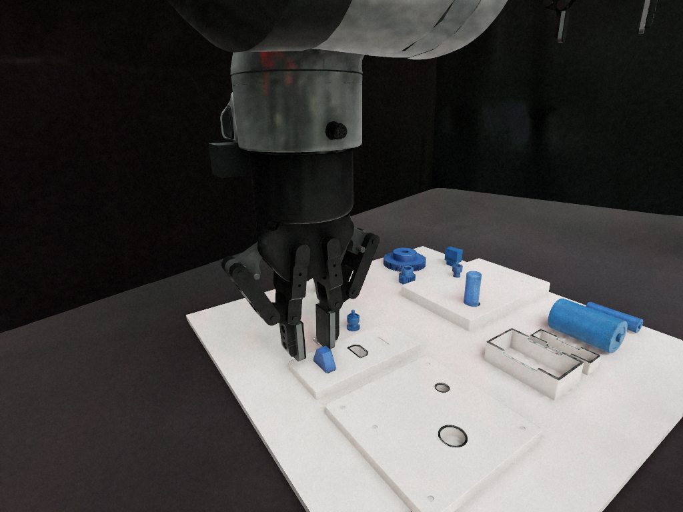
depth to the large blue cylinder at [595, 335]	0.36 m
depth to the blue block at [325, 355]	0.33 m
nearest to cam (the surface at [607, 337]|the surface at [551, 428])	the surface at [551, 428]
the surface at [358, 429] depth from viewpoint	0.27 m
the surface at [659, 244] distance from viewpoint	0.65 m
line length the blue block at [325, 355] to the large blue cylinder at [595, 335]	0.25 m
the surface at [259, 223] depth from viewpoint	0.28 m
